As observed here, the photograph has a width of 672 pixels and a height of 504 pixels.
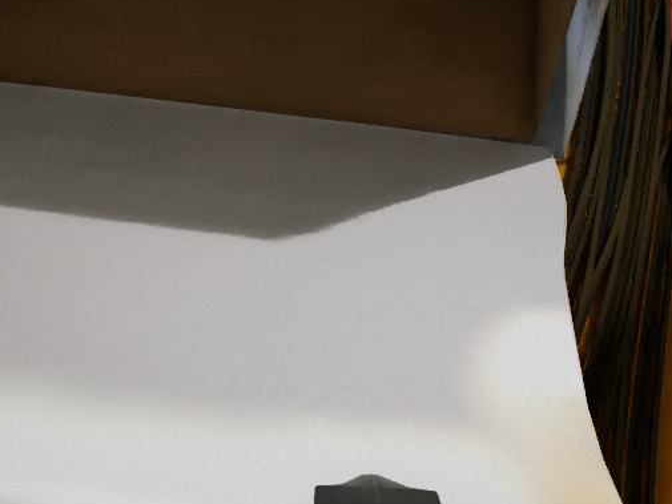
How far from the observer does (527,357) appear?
0.957ft

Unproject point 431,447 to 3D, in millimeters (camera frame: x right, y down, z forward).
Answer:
(25, 51, 251)

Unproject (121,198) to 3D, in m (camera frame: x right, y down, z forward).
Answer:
(-0.076, -0.019, 0.344)

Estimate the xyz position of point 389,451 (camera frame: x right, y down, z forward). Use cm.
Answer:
(1.4, 5.1, 24.8)

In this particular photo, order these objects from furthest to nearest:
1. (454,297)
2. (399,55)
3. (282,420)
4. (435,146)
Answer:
(399,55)
(435,146)
(454,297)
(282,420)

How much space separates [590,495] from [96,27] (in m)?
0.313

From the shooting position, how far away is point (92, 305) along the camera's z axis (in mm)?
288

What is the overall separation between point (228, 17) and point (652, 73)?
0.194 m

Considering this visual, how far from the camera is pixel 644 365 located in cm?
36.2

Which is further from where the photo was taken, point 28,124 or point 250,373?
point 28,124

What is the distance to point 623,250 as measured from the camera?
1.272 feet

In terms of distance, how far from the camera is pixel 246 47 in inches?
17.38

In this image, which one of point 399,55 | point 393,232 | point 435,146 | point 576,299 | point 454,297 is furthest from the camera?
point 399,55

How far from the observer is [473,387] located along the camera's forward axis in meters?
0.276

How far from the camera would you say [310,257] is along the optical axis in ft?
1.056

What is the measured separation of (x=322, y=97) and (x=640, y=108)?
0.139 meters

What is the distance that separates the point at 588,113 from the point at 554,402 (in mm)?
189

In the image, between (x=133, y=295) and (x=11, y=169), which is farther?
(x=11, y=169)

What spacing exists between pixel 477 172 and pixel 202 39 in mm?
145

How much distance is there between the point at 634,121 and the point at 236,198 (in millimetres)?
184

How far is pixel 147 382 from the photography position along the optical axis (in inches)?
10.29

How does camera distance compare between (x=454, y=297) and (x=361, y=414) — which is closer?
(x=361, y=414)

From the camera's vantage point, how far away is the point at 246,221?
1.109 ft
